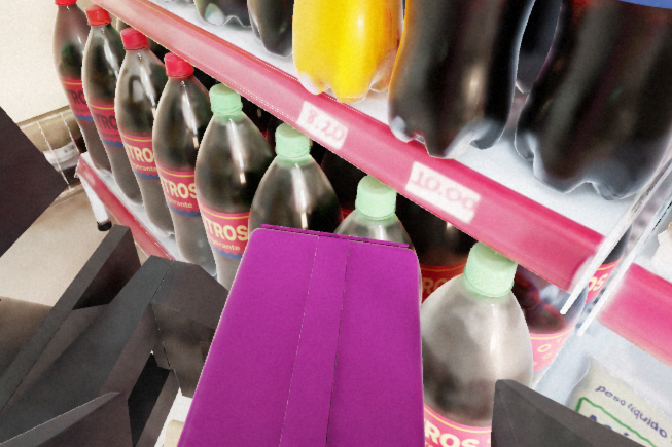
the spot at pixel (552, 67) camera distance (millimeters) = 243
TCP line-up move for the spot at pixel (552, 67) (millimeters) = right: 124, up: 68
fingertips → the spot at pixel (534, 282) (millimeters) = 317
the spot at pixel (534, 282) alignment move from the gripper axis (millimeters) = right: 163, down: 93
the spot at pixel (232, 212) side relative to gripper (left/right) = left
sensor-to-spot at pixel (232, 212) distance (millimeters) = 473
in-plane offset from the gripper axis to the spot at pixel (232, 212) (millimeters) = left: 103, down: 74
